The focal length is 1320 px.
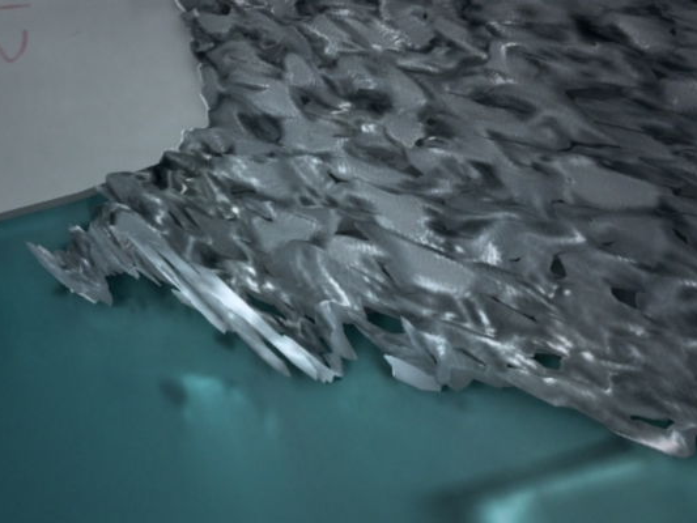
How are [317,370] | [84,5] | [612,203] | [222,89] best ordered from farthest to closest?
[84,5] > [222,89] > [612,203] > [317,370]

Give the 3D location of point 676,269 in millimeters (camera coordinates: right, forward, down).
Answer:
(146, 588, 4)

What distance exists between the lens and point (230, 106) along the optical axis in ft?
2.11

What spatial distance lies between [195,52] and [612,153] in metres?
0.21

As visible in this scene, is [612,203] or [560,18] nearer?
[612,203]

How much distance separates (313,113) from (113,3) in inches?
5.75

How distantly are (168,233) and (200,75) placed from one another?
100 mm

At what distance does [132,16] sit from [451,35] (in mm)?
173

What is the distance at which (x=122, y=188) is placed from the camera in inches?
24.66

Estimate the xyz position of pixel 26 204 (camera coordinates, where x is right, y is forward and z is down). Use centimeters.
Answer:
(-15.2, 62.1, -2.7)

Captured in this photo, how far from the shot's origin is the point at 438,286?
58.6 cm

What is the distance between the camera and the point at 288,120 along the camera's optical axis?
2.085ft

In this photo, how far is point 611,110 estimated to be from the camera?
64.0 cm

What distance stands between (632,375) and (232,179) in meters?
0.20

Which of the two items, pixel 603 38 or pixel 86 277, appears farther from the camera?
pixel 603 38

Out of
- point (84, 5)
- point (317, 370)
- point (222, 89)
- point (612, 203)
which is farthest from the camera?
point (84, 5)

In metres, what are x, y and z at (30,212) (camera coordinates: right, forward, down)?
(-0.151, 0.625, -0.023)

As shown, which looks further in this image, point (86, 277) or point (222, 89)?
point (222, 89)

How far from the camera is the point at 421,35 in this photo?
668 mm

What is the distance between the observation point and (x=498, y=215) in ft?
1.98

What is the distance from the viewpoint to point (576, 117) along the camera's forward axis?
0.63 meters

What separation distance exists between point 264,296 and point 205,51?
0.15 meters

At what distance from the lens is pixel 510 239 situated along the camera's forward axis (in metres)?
0.60
